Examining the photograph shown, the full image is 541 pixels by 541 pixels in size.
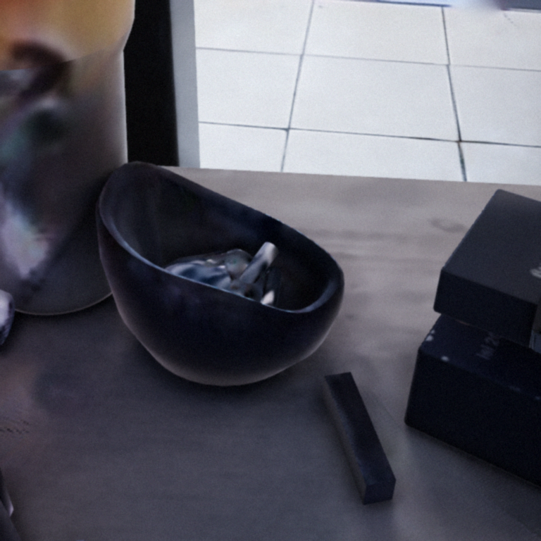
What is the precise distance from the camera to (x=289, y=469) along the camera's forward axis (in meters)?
0.274

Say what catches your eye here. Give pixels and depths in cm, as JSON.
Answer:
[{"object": "dark rectangular block", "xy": [355, 418], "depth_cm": 27.8}, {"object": "cigarette butt", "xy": [270, 277], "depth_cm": 32.1}, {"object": "black ashtray", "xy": [153, 249], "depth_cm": 32.3}, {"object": "dark box", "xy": [456, 414], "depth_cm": 27.1}]

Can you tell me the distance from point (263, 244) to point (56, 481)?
0.423 ft

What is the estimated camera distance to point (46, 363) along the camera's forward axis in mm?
310

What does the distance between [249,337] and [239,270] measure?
0.194 feet

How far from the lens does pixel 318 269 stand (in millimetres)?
317

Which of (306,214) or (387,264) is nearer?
(387,264)

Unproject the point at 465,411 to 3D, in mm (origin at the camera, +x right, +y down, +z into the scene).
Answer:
(67, 48, 268)

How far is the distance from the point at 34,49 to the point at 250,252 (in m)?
0.131

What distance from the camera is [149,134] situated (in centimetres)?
70.4

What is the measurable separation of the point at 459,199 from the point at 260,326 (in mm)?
180

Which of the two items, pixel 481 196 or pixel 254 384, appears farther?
pixel 481 196

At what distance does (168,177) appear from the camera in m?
0.320

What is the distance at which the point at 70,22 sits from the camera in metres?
0.246

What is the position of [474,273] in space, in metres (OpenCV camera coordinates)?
(0.062, 0.001, 0.240)

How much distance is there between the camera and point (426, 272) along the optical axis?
359mm

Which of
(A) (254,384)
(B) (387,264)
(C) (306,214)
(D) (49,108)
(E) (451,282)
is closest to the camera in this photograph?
(E) (451,282)

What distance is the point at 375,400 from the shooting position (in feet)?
0.981
